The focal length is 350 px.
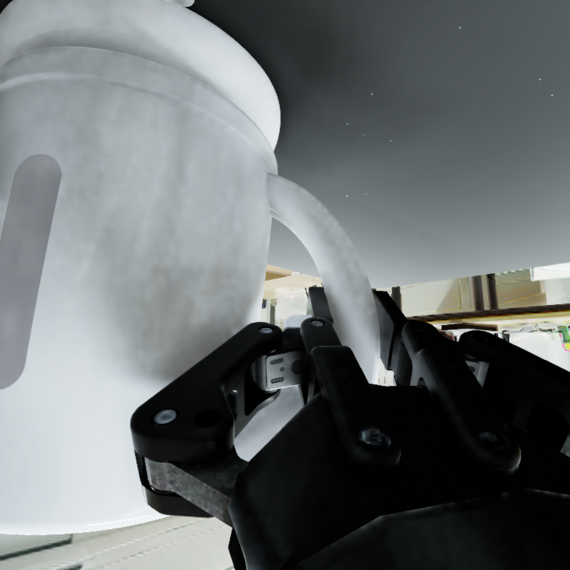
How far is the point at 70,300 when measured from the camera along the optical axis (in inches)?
4.09

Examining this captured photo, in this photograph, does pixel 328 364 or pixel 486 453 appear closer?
pixel 486 453

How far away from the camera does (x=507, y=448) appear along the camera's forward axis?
0.071 metres

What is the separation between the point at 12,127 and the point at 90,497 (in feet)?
0.394

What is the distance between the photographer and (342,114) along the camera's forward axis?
19.2 cm

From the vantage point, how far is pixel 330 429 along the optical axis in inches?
3.26

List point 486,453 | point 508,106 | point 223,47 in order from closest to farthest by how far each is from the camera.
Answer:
1. point 486,453
2. point 223,47
3. point 508,106

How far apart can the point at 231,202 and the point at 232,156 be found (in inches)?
0.74

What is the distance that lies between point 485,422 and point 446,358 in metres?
0.026

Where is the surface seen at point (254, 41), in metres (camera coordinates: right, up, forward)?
(-0.013, 0.104, 0.148)

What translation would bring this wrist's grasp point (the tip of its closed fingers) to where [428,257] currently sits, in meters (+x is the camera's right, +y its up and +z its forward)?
(0.156, 0.047, 0.276)

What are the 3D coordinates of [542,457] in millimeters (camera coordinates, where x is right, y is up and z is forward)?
(57, -38, 78)

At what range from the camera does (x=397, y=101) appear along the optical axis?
0.592 feet

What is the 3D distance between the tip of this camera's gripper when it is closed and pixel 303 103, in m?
0.109

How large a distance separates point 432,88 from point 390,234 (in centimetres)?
21.0

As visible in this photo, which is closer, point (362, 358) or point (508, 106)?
point (362, 358)

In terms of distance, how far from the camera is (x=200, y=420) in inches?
3.29

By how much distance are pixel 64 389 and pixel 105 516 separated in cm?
3.9

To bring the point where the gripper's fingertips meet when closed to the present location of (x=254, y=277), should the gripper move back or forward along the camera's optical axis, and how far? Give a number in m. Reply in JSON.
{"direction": "back", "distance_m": 0.024}

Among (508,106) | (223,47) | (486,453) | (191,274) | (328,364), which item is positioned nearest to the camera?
(486,453)

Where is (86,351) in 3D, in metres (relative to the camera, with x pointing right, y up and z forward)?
(-0.059, -0.020, 0.103)

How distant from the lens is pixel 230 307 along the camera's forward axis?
134mm

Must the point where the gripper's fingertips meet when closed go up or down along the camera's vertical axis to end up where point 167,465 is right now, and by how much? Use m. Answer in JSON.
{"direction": "down", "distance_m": 0.031}

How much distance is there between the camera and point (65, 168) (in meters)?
0.110

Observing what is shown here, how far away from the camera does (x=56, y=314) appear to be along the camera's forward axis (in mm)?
103

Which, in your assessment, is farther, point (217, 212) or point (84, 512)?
point (217, 212)
